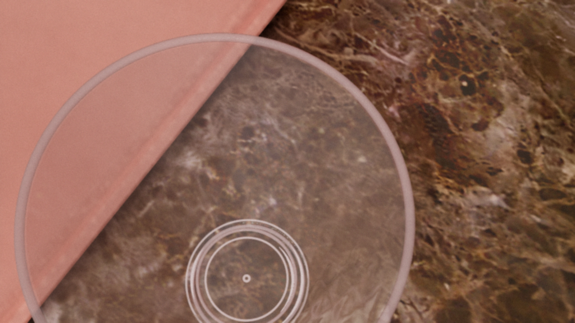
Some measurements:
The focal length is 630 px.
**Question:** Give the 3D distance separating pixel [479, 275] and pixel [553, 38]. Measure in cm. Reply in plain English.
**Answer:** I'd say 12.1cm.

**Question:** At what distance from the camera does pixel [479, 275] appear (cm)? Reply in plain English.
**Answer:** Close to 26.8cm.

**Question:** Compute the depth of pixel [185, 32] in camera coordinates. Measure in cm. Reply in plain English.
**Answer:** I'd say 29.5cm.

**Question:** Measure the straight-line distance from pixel [459, 114] to pixel [494, 233]. Measure in cm. Reply in plain English.
**Answer:** About 5.7cm.

**Question:** How far back from the lens is pixel [492, 211] (cm)? Reply in plain English.
**Answer:** 27.6cm from the camera.

**Question:** How far does pixel [459, 114] lie from the point of view of this shot (cm)? Reply in plain English.
**Answer:** Roughly 28.9cm.

